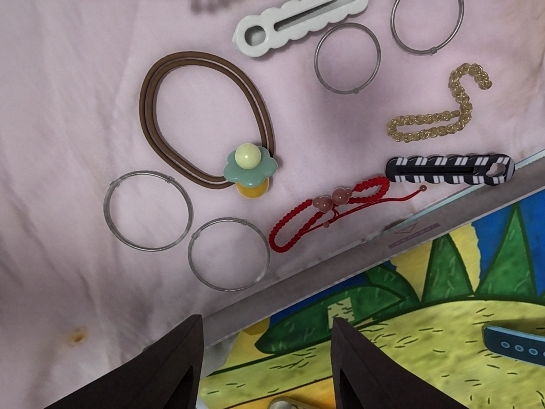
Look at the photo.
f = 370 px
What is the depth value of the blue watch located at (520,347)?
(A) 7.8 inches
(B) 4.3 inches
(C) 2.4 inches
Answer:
(A)
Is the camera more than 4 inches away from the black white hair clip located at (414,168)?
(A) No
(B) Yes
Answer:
(B)
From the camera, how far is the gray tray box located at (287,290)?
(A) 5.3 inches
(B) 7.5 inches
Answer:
(B)
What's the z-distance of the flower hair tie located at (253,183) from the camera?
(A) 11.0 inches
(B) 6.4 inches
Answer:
(B)
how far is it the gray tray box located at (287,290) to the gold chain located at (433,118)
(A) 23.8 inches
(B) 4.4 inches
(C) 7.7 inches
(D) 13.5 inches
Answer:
(B)
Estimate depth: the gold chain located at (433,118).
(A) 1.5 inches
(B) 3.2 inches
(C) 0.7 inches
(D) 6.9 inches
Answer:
(D)
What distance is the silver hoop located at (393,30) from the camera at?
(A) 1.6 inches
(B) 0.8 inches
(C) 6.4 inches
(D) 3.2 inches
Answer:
(C)
